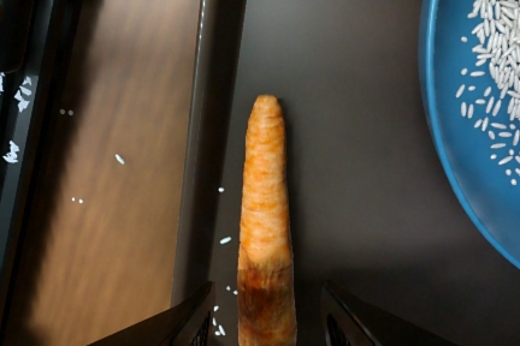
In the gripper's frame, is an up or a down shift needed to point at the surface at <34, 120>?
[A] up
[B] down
[A]
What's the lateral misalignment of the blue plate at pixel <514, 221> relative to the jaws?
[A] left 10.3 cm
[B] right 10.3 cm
[B]
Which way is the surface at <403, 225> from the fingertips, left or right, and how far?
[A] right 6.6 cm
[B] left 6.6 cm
[A]
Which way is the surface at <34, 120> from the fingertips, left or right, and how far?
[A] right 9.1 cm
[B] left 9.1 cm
[B]
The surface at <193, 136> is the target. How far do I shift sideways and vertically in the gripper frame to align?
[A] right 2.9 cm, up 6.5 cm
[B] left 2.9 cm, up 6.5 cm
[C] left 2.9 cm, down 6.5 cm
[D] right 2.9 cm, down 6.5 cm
[B]
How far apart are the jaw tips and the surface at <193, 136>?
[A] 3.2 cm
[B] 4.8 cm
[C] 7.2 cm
[C]
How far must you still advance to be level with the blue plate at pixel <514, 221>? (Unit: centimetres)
0.6 cm
